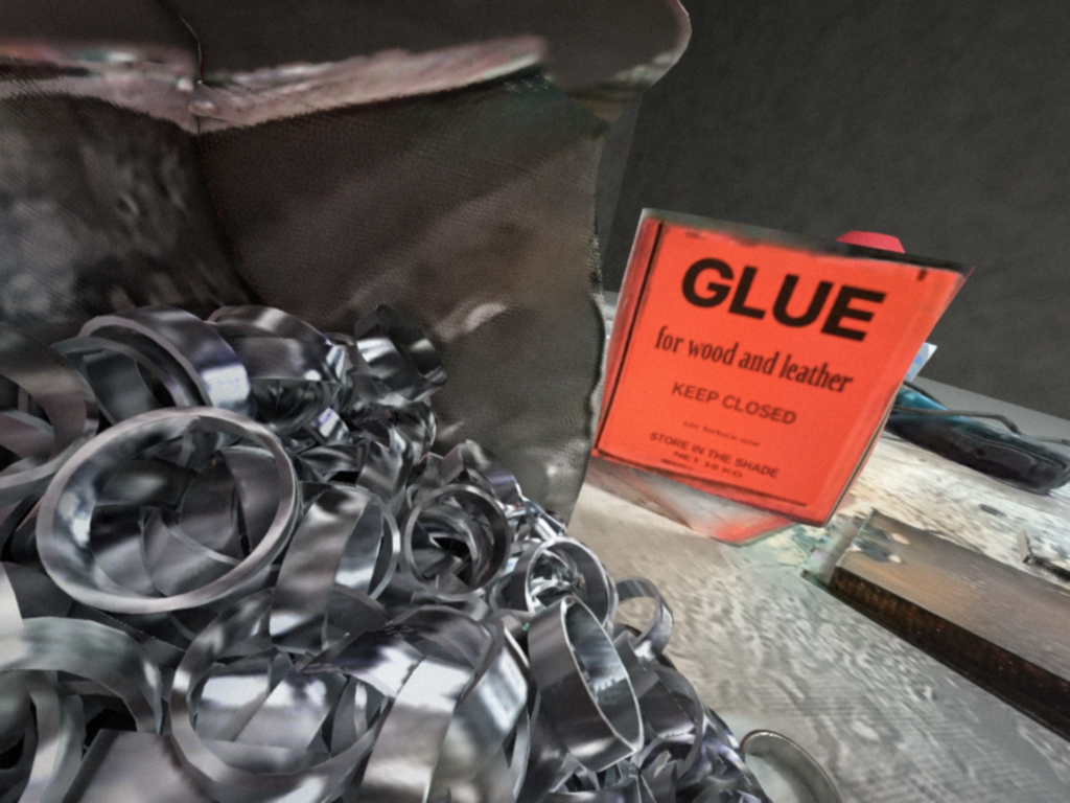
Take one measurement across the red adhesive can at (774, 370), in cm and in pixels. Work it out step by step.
Physical size ≈ 22.5 cm
Edges: (741, 504), (808, 235)
Size in the image = √((808 − 741)² + (504 − 235)²) = 277 px
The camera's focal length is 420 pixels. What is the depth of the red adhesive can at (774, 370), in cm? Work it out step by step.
Depth = focal length × physical size ÷ size in the image = 420 × 22.5 ÷ 277 = 34.1 cm
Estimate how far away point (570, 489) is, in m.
0.25
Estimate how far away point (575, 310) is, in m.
0.21
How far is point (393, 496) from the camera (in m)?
0.17
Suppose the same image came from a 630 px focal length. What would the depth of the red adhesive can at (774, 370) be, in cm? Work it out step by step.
Depth = focal length × physical size ÷ size in the image = 630 × 22.5 ÷ 277 = 51.2 cm
